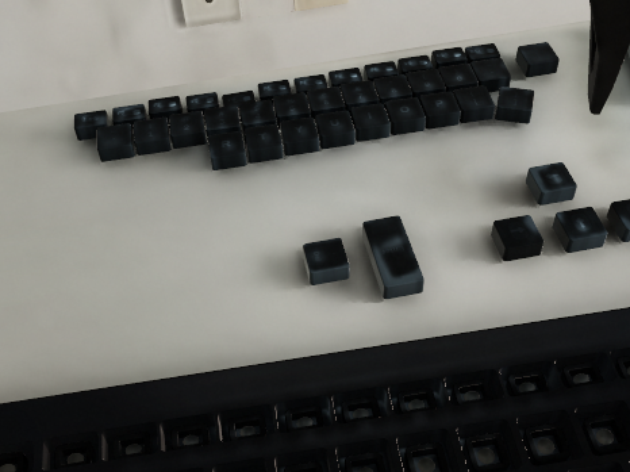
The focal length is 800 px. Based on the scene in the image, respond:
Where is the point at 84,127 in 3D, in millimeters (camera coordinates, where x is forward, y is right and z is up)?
(370, -106, 50)

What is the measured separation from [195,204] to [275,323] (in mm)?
74

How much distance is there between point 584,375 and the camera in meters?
0.264

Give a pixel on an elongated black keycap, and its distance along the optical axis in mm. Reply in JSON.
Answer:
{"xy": [396, 275], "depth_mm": 305}

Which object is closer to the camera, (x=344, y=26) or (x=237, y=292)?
(x=237, y=292)

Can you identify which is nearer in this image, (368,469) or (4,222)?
(368,469)

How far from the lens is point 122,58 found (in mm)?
1273

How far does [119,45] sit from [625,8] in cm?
109.9

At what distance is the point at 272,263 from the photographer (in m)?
0.323

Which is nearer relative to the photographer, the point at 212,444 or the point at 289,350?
the point at 212,444

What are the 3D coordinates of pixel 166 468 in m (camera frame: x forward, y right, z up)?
(0.242, -0.045, -0.071)

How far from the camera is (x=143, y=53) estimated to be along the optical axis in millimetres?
1275

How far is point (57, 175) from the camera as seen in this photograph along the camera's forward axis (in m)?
0.363

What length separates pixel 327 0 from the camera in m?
1.271

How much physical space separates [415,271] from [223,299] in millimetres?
75

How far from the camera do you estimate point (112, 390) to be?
26.0 cm

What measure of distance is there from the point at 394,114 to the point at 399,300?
100 mm

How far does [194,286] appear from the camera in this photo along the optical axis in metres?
0.317
